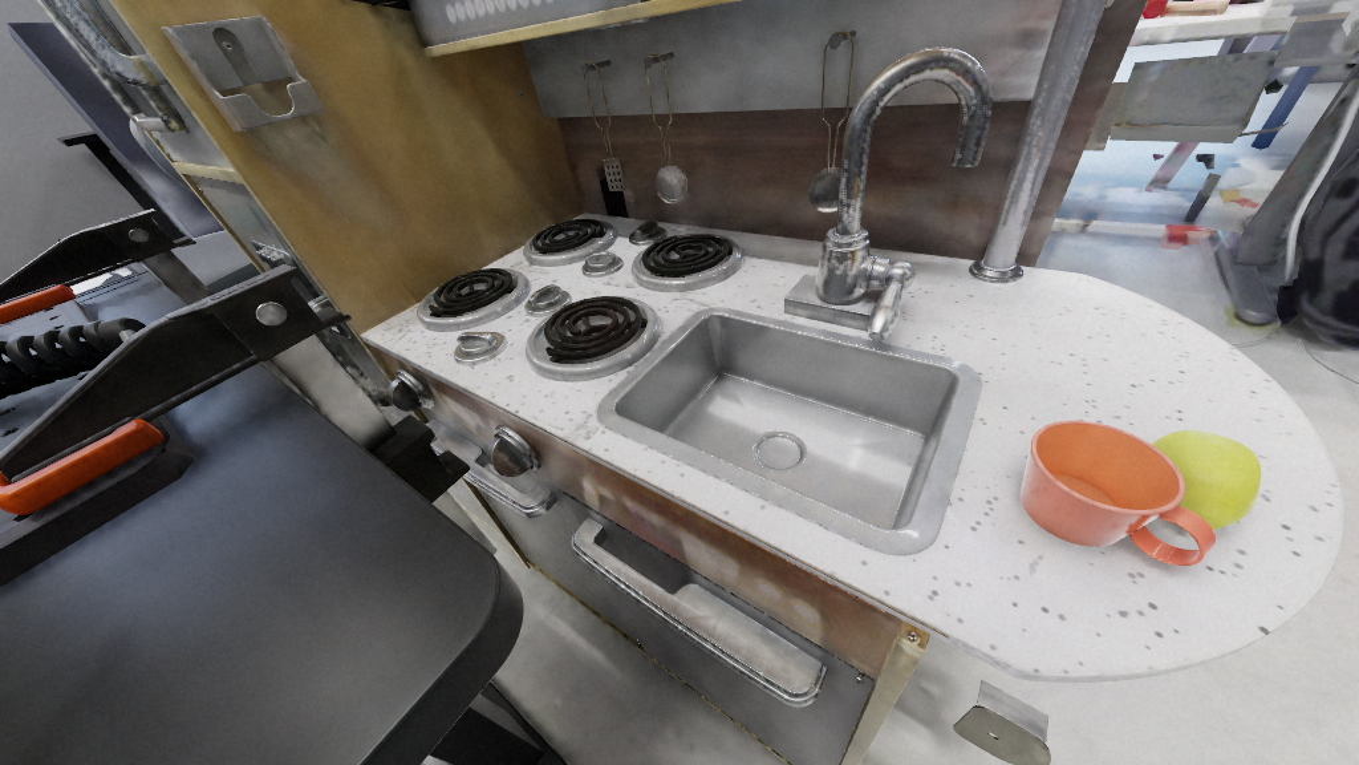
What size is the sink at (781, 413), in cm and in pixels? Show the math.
Physical size ≈ 25.1 cm
Endpoints: (634, 368), (959, 468)
Apparent size = √((959 - 634)² + (468 - 368)²) = 340 px
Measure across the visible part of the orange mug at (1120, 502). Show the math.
Physical size ≈ 5.6 cm
Endpoints: (1112, 544), (1134, 435)
Apparent size = √((1134 - 1112)² + (544 - 435)²) = 111 px
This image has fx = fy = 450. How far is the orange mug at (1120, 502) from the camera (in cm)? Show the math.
Depth = focal length · physical size / apparent size = 450 · 5.6 / 111 = 22.7 cm
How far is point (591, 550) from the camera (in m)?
0.41
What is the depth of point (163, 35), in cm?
35.6
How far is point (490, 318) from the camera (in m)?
0.50
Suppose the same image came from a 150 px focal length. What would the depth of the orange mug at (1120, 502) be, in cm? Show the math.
Depth = focal length · physical size / apparent size = 150 · 5.6 / 111 = 7.6 cm
